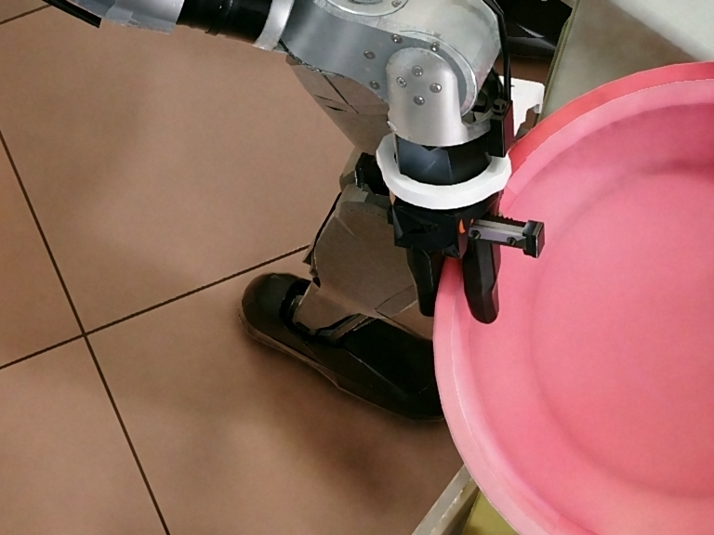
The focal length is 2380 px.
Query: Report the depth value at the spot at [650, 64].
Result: 136 centimetres
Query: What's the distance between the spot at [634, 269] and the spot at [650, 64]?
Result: 12 centimetres
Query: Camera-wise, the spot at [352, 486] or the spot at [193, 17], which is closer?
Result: the spot at [193, 17]
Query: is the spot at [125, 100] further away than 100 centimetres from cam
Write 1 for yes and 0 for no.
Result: 1
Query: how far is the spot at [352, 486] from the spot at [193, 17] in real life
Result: 92 centimetres
